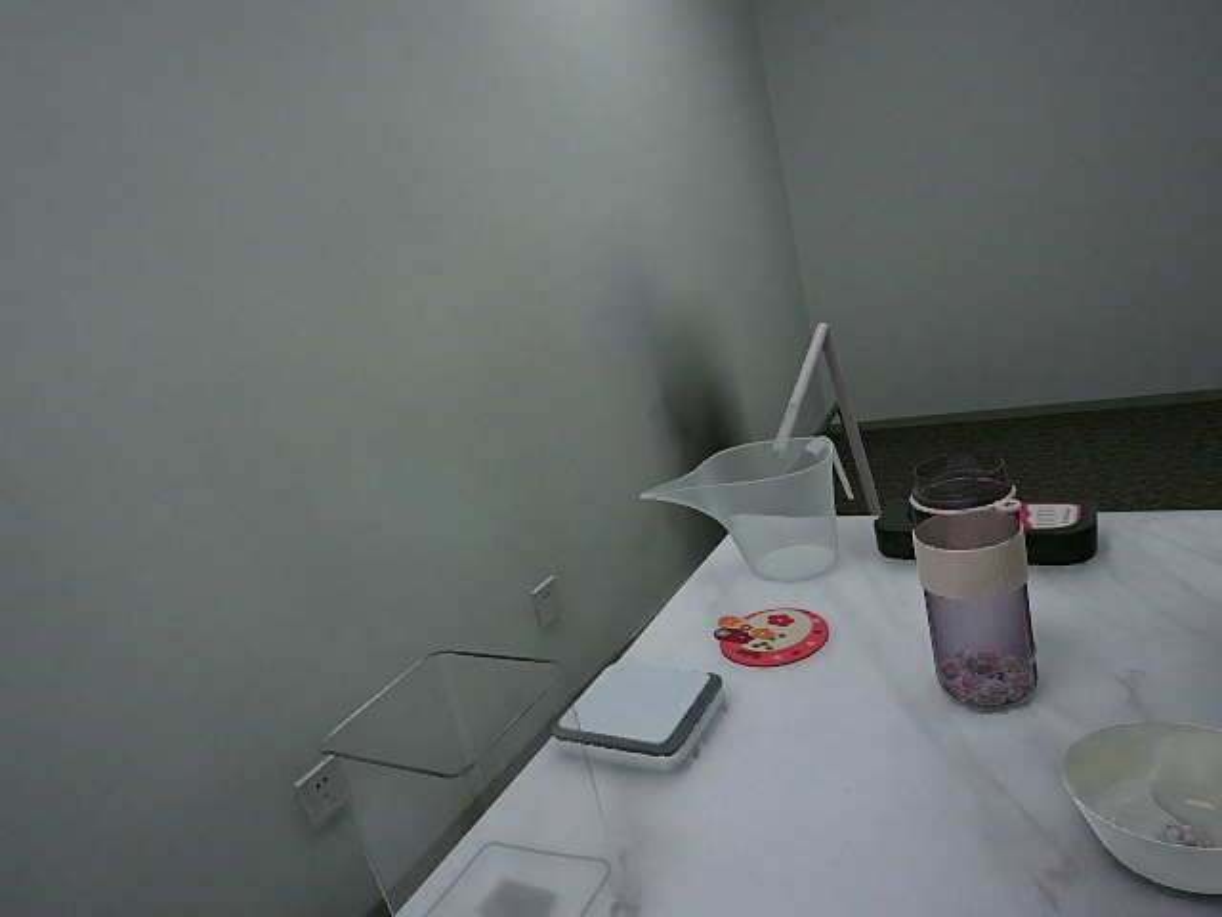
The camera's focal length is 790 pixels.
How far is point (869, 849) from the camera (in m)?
0.542
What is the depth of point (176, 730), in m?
1.261
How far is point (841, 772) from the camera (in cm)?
61.9
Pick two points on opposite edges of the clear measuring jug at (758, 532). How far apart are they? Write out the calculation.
True size ≈ 17.7 cm
Opposite edges: (730, 449), (774, 580)
Apparent size = √((774 − 730)² + (580 − 449)²) = 138 px
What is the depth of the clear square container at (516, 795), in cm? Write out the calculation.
True size ≈ 16.1 cm
Opposite edges: (353, 826), (589, 763)
Apparent size = √((589 − 353)² + (826 − 763)²) = 244 px
Distance = focal length × true size / apparent size = 790 × 16.1 / 244 = 52.1 cm
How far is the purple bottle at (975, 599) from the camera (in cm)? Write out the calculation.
True size ≈ 20.8 cm
Opposite edges: (958, 452), (988, 708)
Apparent size = √((988 − 958)² + (708 − 452)²) = 258 px
Distance = focal length × true size / apparent size = 790 × 20.8 / 258 = 63.7 cm
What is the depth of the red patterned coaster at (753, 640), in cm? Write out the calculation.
True size ≈ 11.3 cm
Opposite edges: (720, 645), (828, 630)
Apparent size = √((828 − 720)² + (645 − 630)²) = 109 px
Distance = focal length × true size / apparent size = 790 × 11.3 / 109 = 81.9 cm
